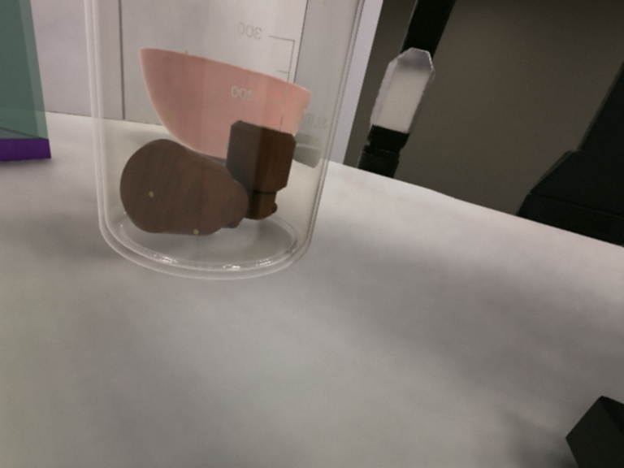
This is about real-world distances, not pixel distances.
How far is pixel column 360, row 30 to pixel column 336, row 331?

984 millimeters

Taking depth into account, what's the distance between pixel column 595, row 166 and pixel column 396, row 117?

321 millimeters

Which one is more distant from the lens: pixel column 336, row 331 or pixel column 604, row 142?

Pixel column 604, row 142

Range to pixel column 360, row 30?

816 millimeters

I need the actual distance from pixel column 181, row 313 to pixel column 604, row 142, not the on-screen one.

629 millimeters

